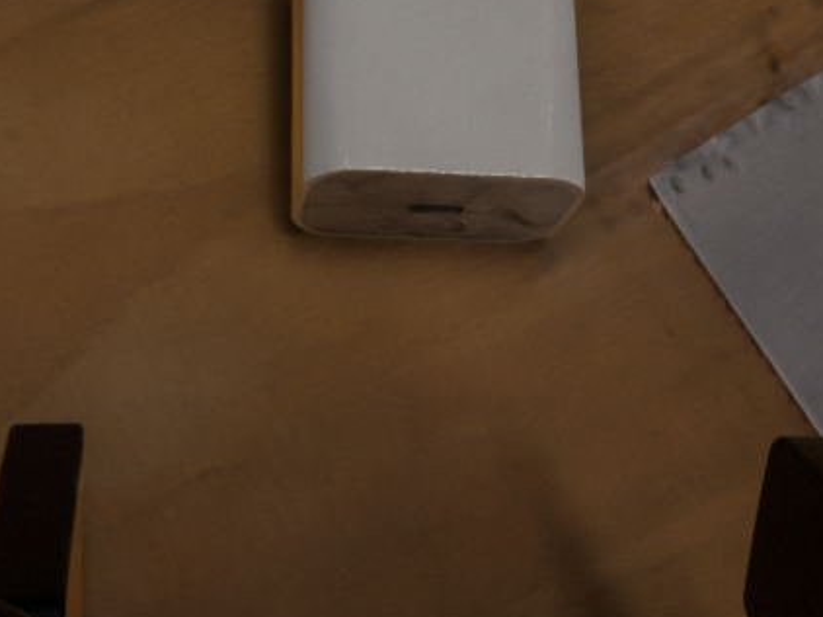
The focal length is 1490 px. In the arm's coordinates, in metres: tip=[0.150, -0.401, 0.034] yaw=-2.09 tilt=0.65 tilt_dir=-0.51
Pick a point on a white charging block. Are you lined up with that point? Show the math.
White charging block: at (404, 49)
Spot straight below the gripper: (336, 549)
Gap right in the image ≈ 0.007 m
Gap up in the image ≈ 0.067 m
Image right, in the arm's axes = (cos(yaw), sin(yaw)) = (cos(-2.09), sin(-2.09)) = (-0.496, -0.868)
Image up, in the arm's axes = (-sin(yaw), cos(yaw)) = (0.868, -0.496)
Move = gap right × image right + gap up × image up = 0.007 × (-0.496, -0.868) + 0.067 × (0.868, -0.496) = (0.055, -0.039) m
New position = tip + move = (0.150, -0.401) + (0.055, -0.039) = (0.205, -0.440) m
Length of the move = √(0.055² + (-0.039)²) = 0.067 m
Lined up (within 0.02 m)? 0.067 ≥ 0.02, so no
